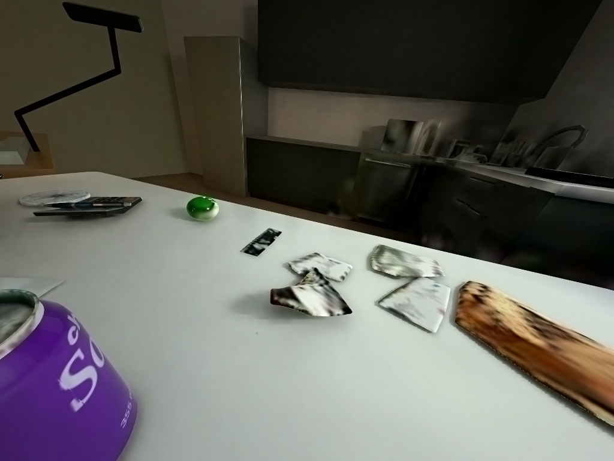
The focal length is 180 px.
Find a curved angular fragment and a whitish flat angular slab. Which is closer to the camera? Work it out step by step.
Curved angular fragment: at (316, 302), depth: about 21.8 cm
Whitish flat angular slab: at (418, 299), depth: about 28.0 cm
Comparison: 21.8 < 28.0
Closer: curved angular fragment
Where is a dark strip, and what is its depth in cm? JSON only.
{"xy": [256, 243], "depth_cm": 36.8}
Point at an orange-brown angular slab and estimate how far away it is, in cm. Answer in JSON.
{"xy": [529, 331], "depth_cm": 23.3}
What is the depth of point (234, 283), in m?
0.27
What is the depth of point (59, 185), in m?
0.51
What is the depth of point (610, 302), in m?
0.34
